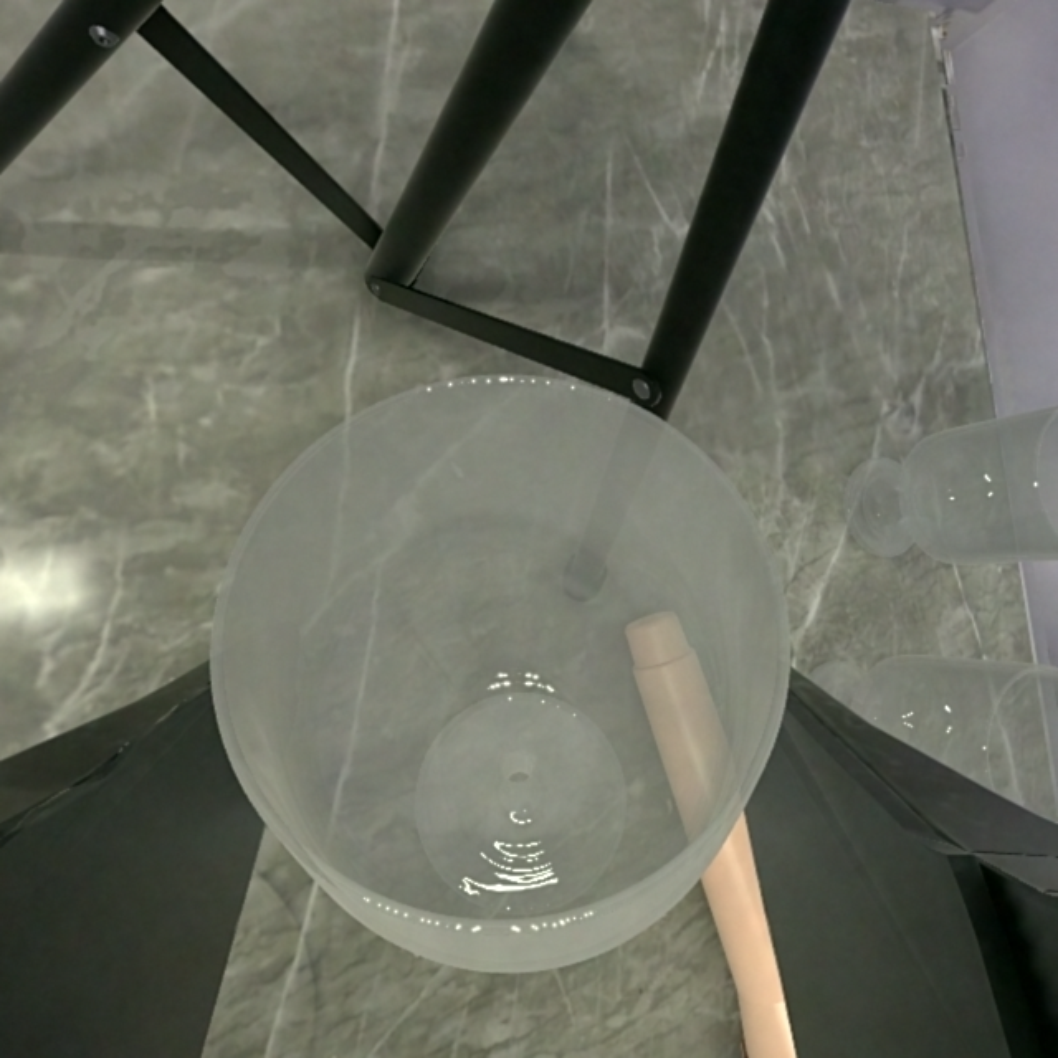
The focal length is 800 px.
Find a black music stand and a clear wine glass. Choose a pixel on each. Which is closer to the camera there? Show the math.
Black music stand: pixel (63, 47), depth ~ 18.6 cm
Clear wine glass: pixel (395, 627), depth ~ 16.4 cm
Comparison: 16.4 < 18.6
Answer: clear wine glass
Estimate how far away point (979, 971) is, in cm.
6.4
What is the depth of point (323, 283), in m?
0.339
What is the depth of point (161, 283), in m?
0.315
